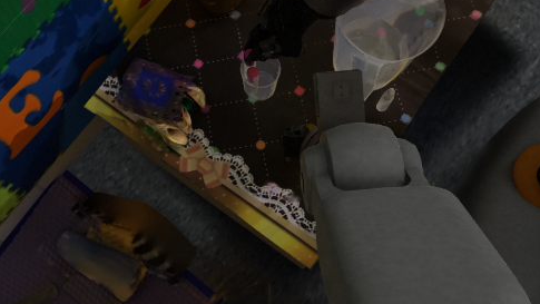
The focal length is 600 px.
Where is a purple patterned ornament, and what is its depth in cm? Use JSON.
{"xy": [146, 98], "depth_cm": 88.6}
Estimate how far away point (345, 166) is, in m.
0.476
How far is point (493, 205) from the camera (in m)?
0.837
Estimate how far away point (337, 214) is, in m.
0.402
